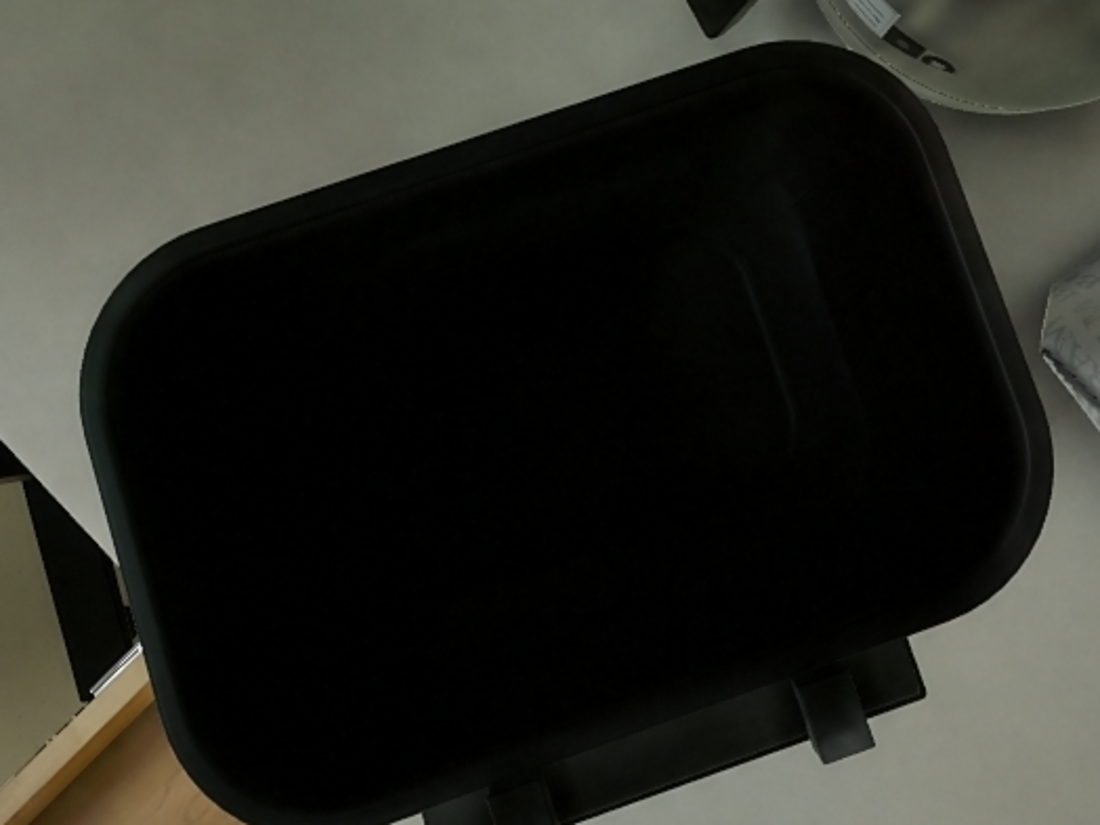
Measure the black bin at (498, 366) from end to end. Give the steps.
True size ≈ 19.1 cm
Edges: (134, 625), (1016, 335)
Size in pixels = √((1016 − 134)² + (625 − 335)²) = 928 px
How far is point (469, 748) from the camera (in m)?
0.193
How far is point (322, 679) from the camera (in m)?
0.242
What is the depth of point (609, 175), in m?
0.243
